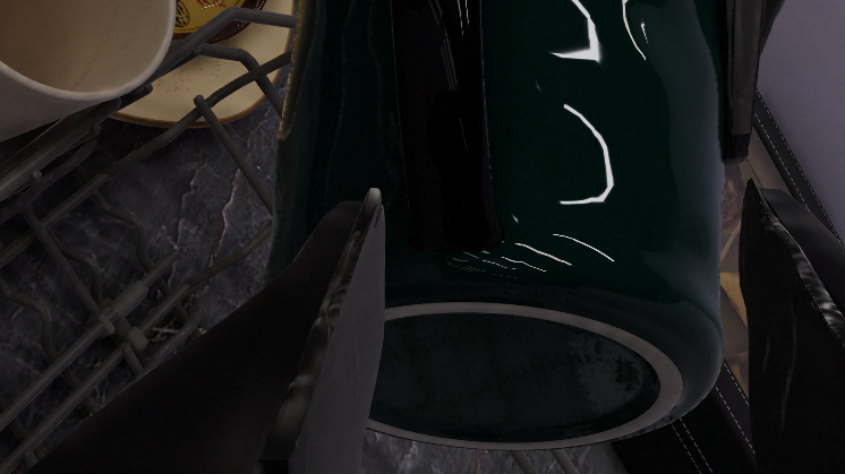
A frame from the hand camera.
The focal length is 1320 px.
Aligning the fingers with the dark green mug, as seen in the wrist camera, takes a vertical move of 0.01 m up.
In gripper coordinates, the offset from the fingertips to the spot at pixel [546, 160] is 0.00 m to the left, 0.01 m up and 0.04 m forward.
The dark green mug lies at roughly 0.22 m from the camera.
